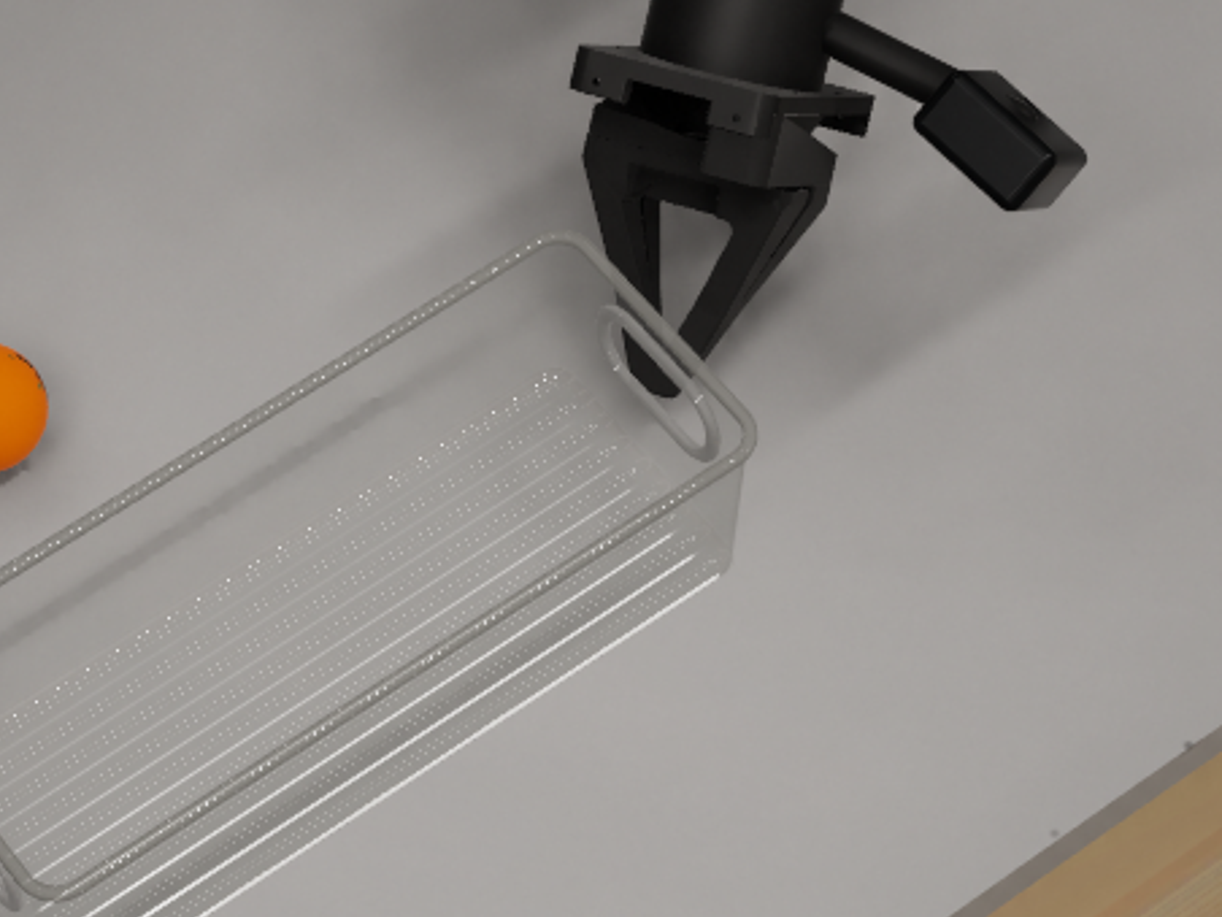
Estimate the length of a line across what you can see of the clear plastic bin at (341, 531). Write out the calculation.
True span ≈ 11.7 cm
Edge pixels: (213, 432), (432, 765)
Span in the image = √((432 - 213)² + (765 - 432)²) = 399 px
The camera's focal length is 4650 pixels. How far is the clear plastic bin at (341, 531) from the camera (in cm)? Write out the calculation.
Depth = focal length × true span / span in the image = 4650 × 11.7 / 399 = 136.4 cm
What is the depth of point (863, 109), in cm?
143.3
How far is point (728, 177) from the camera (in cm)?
136.0
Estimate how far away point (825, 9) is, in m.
1.39
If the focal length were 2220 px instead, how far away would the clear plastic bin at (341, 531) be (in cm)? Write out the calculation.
Depth = focal length × true span / span in the image = 2220 × 11.7 / 399 = 65.1 cm
